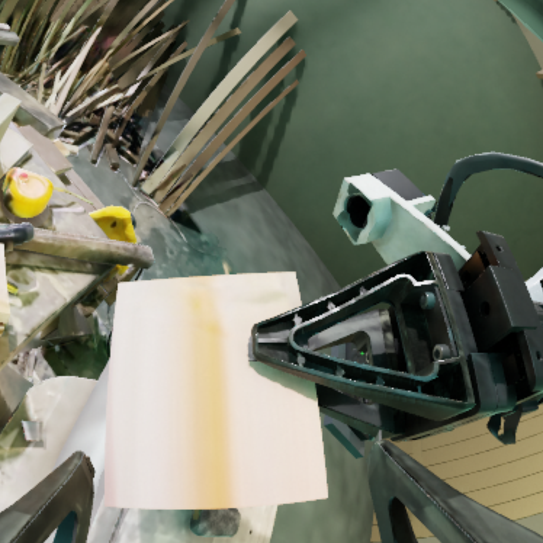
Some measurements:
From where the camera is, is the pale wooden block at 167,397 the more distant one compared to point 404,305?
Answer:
No.
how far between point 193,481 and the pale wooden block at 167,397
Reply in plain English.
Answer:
Measured point to point, point 193,481 and the pale wooden block at 167,397 are 0.030 m apart.
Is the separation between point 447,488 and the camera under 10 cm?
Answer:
Yes.
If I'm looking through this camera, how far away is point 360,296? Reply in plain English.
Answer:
The distance between the lens and point 360,296 is 0.115 m.
